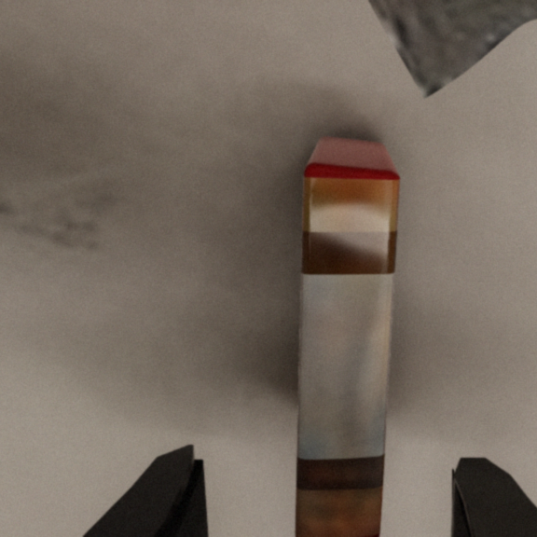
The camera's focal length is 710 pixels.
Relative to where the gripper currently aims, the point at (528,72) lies 4.5 cm to the right and 8.9 cm up.
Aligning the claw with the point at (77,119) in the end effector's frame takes 5.8 cm to the left and 7.8 cm up.
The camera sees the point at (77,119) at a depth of 16.5 cm.
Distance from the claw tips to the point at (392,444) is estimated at 4.1 cm.
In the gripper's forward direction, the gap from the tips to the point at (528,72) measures 3.7 cm.
